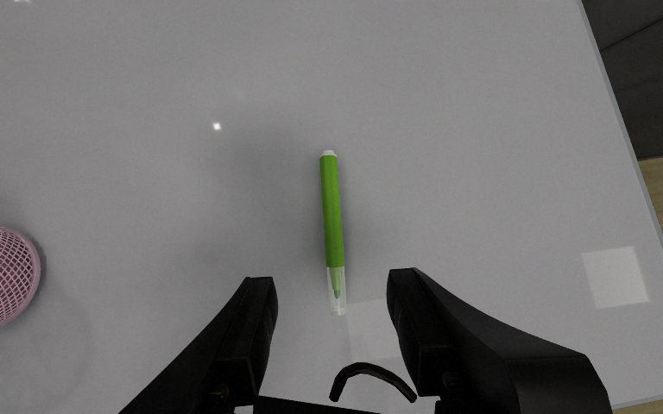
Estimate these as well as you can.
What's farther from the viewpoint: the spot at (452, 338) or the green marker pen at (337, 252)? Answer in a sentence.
From the camera's viewpoint, the farther of the spot at (452, 338) and the green marker pen at (337, 252) is the green marker pen at (337, 252).

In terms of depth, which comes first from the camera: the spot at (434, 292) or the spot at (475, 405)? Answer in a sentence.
Measured from the camera, the closer of the spot at (434, 292) and the spot at (475, 405) is the spot at (475, 405).

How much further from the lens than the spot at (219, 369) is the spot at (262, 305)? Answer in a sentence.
The spot at (262, 305) is farther from the camera than the spot at (219, 369) by 2.1 cm.

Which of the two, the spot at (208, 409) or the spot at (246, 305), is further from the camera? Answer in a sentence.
Of the spot at (208, 409) and the spot at (246, 305), the more remote from the camera is the spot at (246, 305).

